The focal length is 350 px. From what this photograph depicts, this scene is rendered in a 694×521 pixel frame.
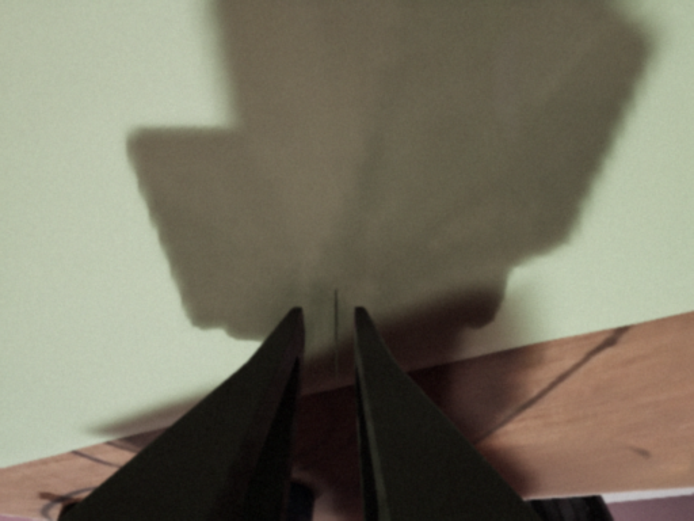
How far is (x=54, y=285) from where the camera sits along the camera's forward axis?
11.3 centimetres

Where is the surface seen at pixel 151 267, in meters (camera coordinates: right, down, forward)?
(-0.061, 0.002, 0.109)

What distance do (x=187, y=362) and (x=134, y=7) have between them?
113 mm

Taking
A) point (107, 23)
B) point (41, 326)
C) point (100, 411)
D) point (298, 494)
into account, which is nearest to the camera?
point (107, 23)

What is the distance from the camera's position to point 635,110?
82 mm

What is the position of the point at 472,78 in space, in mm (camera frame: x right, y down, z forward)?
(28, -41, 79)

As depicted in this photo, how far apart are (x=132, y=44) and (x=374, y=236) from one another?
0.237 ft

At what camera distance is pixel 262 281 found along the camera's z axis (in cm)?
11.2

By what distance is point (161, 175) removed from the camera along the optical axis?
0.091 metres

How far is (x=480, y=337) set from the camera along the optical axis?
0.129 metres

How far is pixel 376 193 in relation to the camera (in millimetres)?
95

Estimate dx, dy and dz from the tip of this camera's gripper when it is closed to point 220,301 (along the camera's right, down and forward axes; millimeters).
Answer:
(-37, -6, 4)

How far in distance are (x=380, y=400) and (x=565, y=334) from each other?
10.2 cm

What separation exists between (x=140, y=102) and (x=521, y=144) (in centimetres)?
9.2

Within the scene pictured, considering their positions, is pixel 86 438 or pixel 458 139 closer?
pixel 458 139

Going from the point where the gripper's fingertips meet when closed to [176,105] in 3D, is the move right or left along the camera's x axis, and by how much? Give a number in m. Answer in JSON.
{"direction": "left", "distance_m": 0.034}

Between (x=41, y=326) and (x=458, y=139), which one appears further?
(x=41, y=326)

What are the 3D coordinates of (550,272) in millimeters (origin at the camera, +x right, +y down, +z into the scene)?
(65, 4, 111)

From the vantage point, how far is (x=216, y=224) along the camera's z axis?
10.0 cm

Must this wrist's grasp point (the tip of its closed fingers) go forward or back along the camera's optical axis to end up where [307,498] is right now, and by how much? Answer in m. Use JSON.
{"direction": "forward", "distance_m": 0.091}

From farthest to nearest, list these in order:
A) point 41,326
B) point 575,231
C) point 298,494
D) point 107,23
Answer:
point 298,494, point 41,326, point 575,231, point 107,23

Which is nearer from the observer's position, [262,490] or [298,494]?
[262,490]

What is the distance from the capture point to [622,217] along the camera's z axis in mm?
99

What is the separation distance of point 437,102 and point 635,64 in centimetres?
4.3

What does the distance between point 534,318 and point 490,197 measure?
5.4 centimetres

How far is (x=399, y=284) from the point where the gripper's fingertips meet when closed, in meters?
0.026

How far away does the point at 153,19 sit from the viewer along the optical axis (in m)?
0.072
